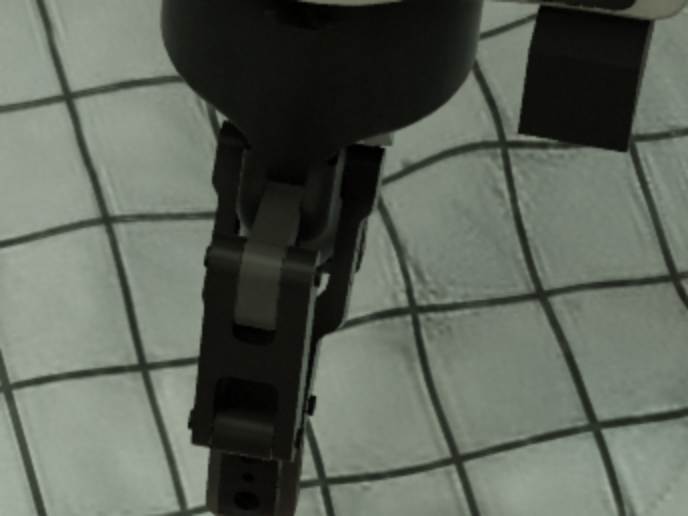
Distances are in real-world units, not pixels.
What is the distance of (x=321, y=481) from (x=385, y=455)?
0.070 feet

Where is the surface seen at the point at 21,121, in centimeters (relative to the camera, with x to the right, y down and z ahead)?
(-9.0, -3.8, 140.5)

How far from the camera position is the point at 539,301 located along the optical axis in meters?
1.378

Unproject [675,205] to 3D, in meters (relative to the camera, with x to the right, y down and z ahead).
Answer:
(0.092, -0.015, 1.403)

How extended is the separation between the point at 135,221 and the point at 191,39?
0.726ft

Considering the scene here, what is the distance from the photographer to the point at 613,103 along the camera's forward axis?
1.130 meters

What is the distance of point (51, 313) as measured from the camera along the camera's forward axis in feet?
4.458

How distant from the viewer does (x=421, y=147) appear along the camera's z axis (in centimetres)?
140.2

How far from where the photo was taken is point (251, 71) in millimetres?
1155

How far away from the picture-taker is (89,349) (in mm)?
1352

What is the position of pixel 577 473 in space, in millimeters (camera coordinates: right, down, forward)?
(62, 57, 1339)

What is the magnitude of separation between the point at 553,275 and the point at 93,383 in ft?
0.436

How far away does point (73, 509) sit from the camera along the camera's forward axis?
51.94 inches

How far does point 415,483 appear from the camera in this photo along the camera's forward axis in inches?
52.63

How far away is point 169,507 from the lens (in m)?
1.327

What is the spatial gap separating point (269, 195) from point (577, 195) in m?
0.241
